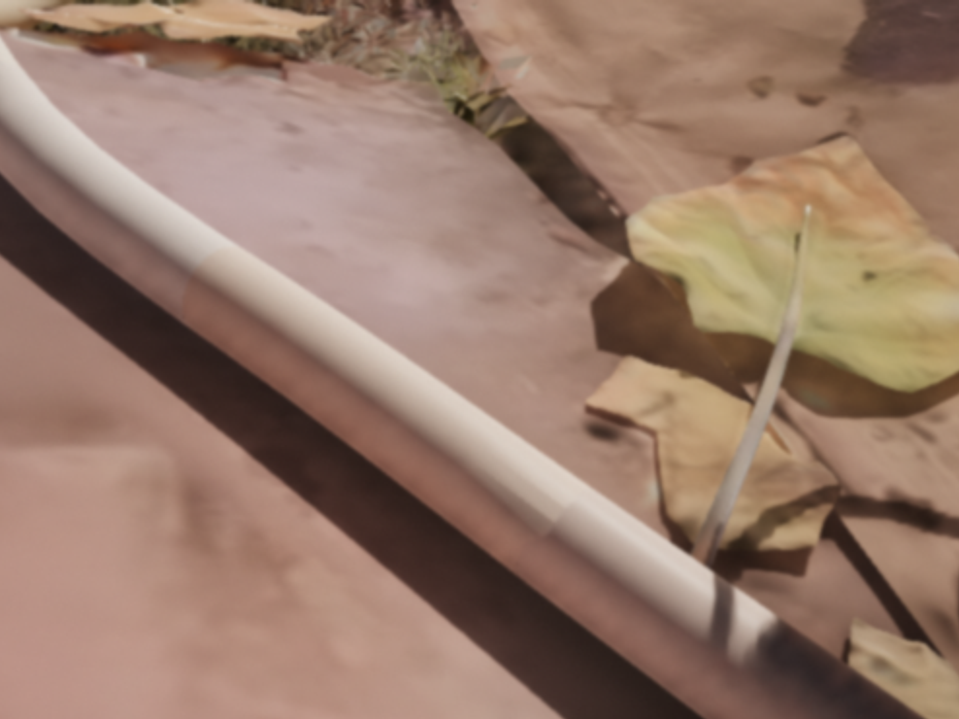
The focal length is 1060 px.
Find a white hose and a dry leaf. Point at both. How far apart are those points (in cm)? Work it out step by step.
White hose: at (503, 480), depth ≈ 25.5 cm
Dry leaf: at (191, 26), depth ≈ 49.5 cm
Offset across the image ≈ 23.1 cm
Depth offset = 49.5 − 25.5 = 24.0 cm
Distance = √(offset across the image² + depth offset²) = √(23.1² + 24.0²) = 33.3 cm
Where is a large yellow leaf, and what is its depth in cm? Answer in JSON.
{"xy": [859, 300], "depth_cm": 37.0}
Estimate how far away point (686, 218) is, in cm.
39.4
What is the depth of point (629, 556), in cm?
24.0
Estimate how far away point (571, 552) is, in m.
0.244
